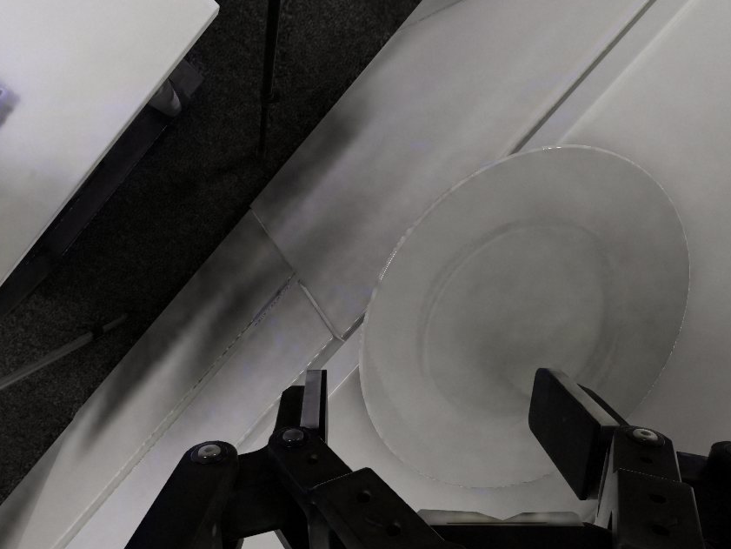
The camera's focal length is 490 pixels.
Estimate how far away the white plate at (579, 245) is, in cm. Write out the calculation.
Actual span ≈ 24.0 cm
Edges: (373, 424), (673, 204)
Span in pixels = √((673 − 373)² + (424 − 204)²) = 372 px
Distance = focal length × actual span / span in pixels = 490 × 24.0 / 372 = 31.6 cm
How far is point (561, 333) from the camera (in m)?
0.35
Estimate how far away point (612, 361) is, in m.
0.37
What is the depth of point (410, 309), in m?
0.31
